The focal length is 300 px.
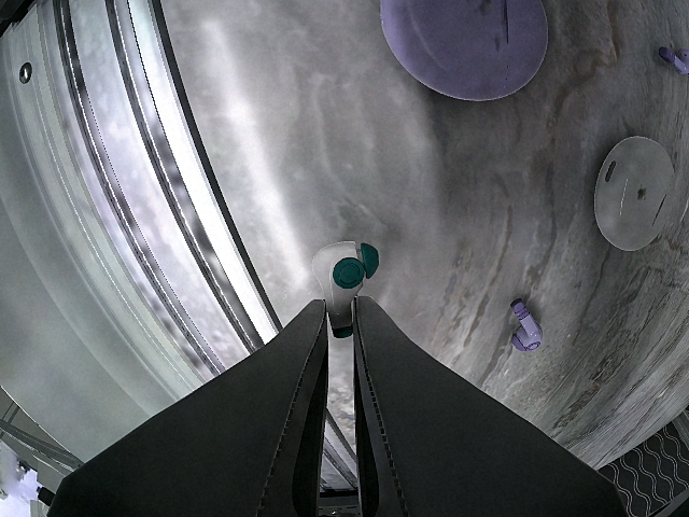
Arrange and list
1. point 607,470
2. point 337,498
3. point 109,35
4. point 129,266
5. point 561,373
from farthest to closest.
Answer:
1. point 607,470
2. point 337,498
3. point 561,373
4. point 129,266
5. point 109,35

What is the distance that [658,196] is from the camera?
72mm

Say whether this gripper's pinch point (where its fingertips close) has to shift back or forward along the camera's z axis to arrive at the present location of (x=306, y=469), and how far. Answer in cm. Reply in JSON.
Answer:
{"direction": "back", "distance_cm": 3.1}

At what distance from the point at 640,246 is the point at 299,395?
0.14m

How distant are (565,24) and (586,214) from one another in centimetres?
7.8

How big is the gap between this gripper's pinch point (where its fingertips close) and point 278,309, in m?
0.04

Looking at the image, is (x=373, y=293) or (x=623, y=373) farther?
(x=623, y=373)

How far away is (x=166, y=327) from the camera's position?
12.9 cm

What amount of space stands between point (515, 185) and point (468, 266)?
0.04m

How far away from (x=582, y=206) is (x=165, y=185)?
0.17m

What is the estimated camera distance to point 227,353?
5.38 inches

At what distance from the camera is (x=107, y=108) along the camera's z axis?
0.258ft

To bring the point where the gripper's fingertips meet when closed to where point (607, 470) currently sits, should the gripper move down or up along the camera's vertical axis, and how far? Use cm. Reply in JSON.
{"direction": "down", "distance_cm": 44.9}

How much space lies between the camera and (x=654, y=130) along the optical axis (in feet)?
0.26

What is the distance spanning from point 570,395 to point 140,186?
0.29m

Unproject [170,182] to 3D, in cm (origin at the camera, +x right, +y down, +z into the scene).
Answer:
(-6.5, -2.9, 9.8)

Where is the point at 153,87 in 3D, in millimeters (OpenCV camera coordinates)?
(-65, -58, 77)

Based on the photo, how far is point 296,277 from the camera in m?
0.11

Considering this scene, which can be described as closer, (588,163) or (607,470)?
(588,163)

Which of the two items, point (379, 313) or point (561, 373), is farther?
point (561, 373)

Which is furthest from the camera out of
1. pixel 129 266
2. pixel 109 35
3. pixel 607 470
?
pixel 607 470

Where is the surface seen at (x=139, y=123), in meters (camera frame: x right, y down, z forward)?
(-0.074, -0.049, 0.084)

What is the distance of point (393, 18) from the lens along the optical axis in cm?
5.7

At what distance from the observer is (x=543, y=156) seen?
0.294 feet

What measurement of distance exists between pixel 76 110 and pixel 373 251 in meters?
0.13

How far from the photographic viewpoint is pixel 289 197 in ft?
0.32

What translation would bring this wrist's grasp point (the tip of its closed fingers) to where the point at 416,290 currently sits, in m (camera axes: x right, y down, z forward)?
(0.029, -0.004, 0.030)
